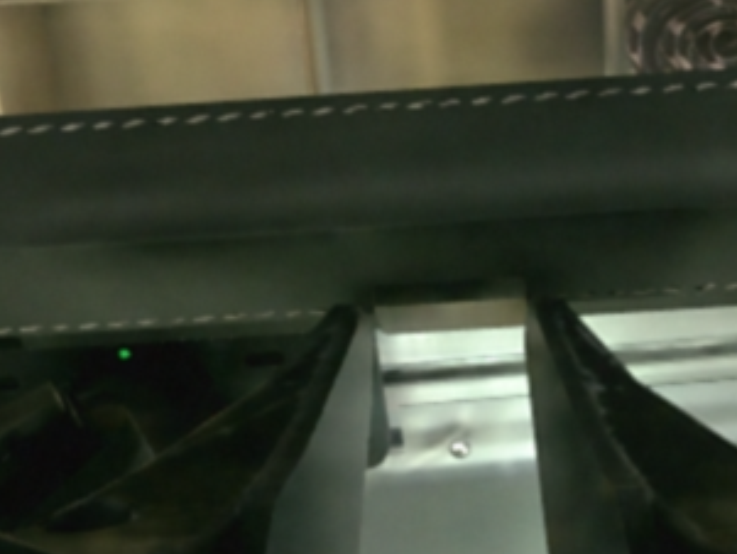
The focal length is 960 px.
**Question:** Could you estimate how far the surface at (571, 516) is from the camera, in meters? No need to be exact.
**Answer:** 0.11m.

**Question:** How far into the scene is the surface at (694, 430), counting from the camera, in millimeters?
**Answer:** 92mm.

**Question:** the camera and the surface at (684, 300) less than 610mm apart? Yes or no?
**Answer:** Yes.

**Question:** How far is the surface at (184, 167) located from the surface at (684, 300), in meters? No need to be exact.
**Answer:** 0.24m.

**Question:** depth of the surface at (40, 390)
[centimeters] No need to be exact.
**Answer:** 32cm.

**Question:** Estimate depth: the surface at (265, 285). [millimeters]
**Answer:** 149mm.

